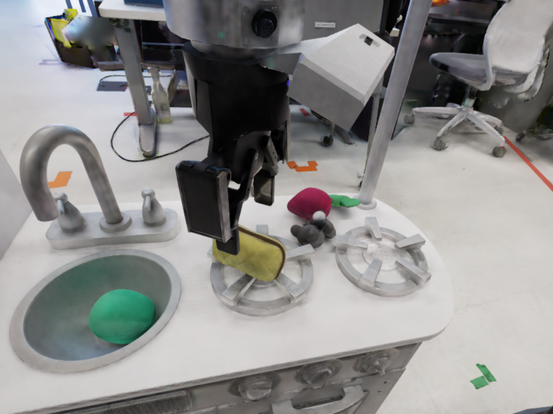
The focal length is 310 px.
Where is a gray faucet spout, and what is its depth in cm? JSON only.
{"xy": [93, 161], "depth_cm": 35.7}
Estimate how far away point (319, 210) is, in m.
0.457
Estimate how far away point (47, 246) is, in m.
0.403
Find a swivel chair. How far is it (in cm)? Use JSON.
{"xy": [507, 48], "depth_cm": 161.9}
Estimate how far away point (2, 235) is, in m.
0.385
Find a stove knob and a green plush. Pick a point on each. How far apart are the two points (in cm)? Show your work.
Stove knob: pixel (260, 387), depth: about 33.8 cm
Green plush: pixel (124, 314), depth: about 34.9 cm
Gap in the image plane: about 17.2 cm
Depth gap = 34.9 - 33.8 = 1.1 cm
Straight-line distance = sqrt(gap in the image plane^2 + depth gap^2) = sqrt(17.2^2 + 1.1^2) = 17.2 cm
